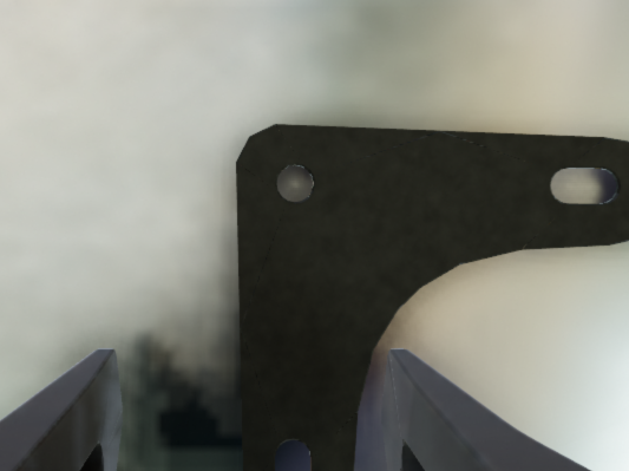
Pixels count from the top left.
To center the gripper on the spot at (588, 244), go left or right? Use a full sentence. Answer: The side of the gripper that the spot at (588, 244) is on is the right.
To center the gripper on the black corner bracket at (331, 259), go left or right? Use a full sentence. Answer: The side of the gripper that the black corner bracket at (331, 259) is on is the right.
To center the gripper on the spot at (373, 303), go left or right? Use a full sentence. Answer: The side of the gripper that the spot at (373, 303) is on is the right.
To center the gripper on the spot at (537, 215), go left or right? Use a full sentence. Answer: The side of the gripper that the spot at (537, 215) is on is the right.
Question for the scene: gripper goes 44 millimetres ahead in its facing direction — is the black corner bracket at (331, 259) still beyond it? (Y/N) Answer: N
Still short of the spot at (588, 244) after the jaws advance 10 millimetres straight ahead? (Y/N) Answer: Y
Need depth of the spot at (373, 303) from the camera. Use a full sentence. Answer: The scene depth at the spot at (373, 303) is 124 millimetres.
What's the along-axis gap between the gripper tips and the spot at (537, 215)? Use a full sentence. Answer: The remaining forward travel before the fingers are even with the spot at (537, 215) is 23 millimetres.
